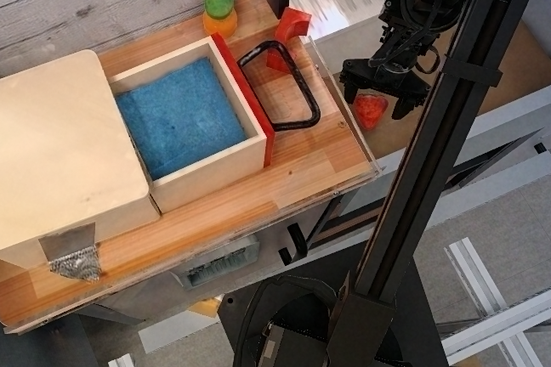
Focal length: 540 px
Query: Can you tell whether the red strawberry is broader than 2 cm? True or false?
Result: True.
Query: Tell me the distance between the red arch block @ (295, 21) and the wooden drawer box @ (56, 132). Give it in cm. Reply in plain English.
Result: The estimated distance from the wooden drawer box @ (56, 132) to the red arch block @ (295, 21) is 27.7 cm.
